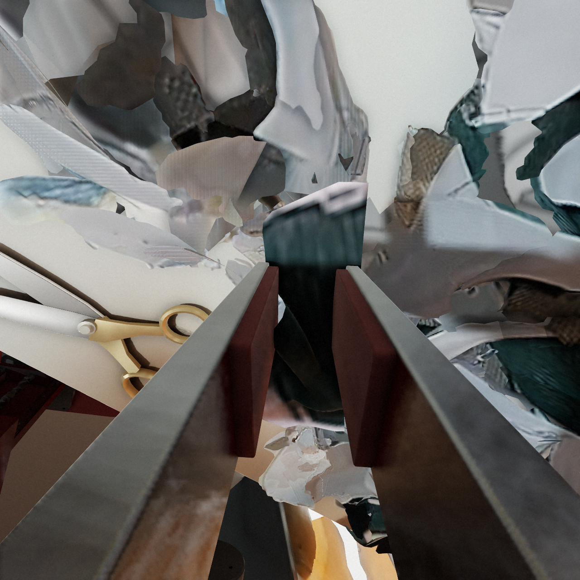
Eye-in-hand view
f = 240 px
Next: the scissors seen at column 91, row 324 or the fabric scrap seen at column 477, row 332, which is closer to the camera? Answer in a sentence. -> Between the scissors seen at column 91, row 324 and the fabric scrap seen at column 477, row 332, the one more in the foreground is the scissors.
How far does the camera sit from the brown textured scrap seen at column 419, row 151? Answer in a sentence. -> In camera coordinates, the brown textured scrap seen at column 419, row 151 has a depth of 0.214 metres.
Is the gap between the camera and the surface at column 55, row 324 smaller than 0.14 metres? Return a boolean. -> false
depth of the surface at column 101, row 58
Answer in a sentence. -> The z-distance from the camera to the surface at column 101, row 58 is 0.091 metres.
What is the distance between the camera and the surface at column 495, row 327? Answer in a sentence. -> The distance from the camera to the surface at column 495, row 327 is 0.206 metres.
